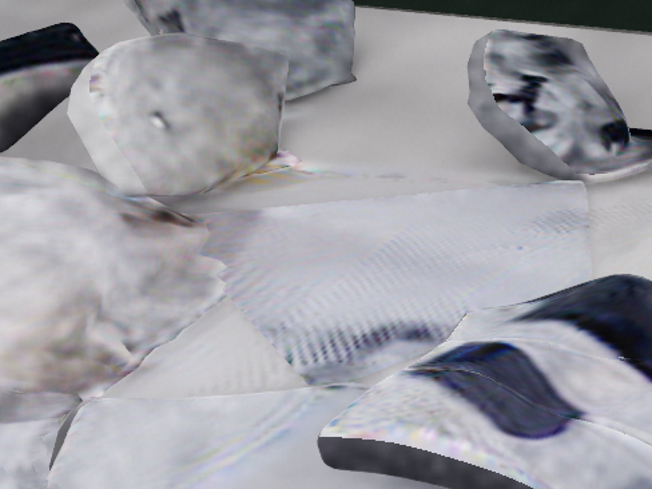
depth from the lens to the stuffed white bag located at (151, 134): 1.38 m.
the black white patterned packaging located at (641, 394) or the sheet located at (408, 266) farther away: The sheet.
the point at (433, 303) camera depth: 1.16 m.
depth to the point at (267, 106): 1.48 m.
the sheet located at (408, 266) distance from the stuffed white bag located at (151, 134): 0.34 m.
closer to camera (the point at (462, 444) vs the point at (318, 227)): The point at (462, 444).
